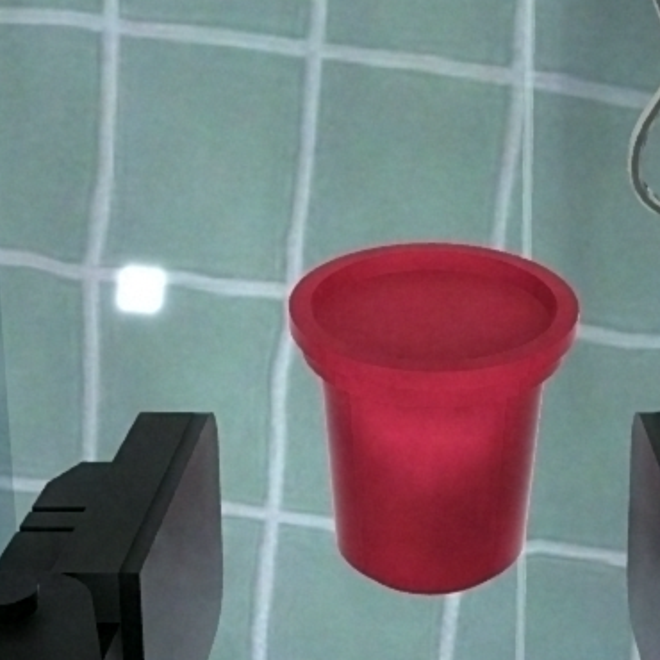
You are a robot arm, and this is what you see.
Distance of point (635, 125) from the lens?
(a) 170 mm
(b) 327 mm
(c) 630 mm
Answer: a
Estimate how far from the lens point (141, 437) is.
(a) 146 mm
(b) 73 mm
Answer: a
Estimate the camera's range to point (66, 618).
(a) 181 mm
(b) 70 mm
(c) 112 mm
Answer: c
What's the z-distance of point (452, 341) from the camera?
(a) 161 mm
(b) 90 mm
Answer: a
